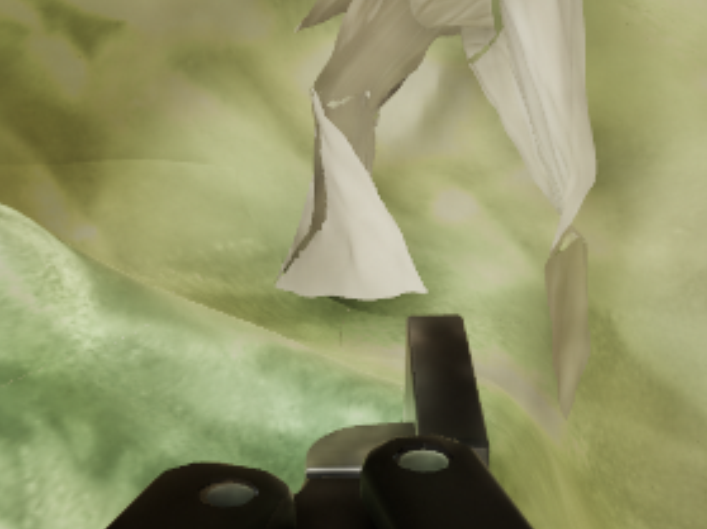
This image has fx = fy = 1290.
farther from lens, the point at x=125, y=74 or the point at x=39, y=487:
the point at x=125, y=74
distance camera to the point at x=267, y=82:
32 centimetres
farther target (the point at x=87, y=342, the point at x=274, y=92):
the point at x=274, y=92
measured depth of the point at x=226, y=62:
31 centimetres
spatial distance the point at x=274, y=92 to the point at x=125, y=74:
4 centimetres
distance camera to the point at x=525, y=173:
34 centimetres
